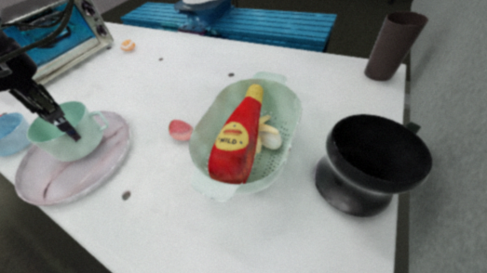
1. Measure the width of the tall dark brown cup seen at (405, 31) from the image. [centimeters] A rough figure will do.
8
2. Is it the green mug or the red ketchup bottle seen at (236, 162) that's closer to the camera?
red ketchup bottle
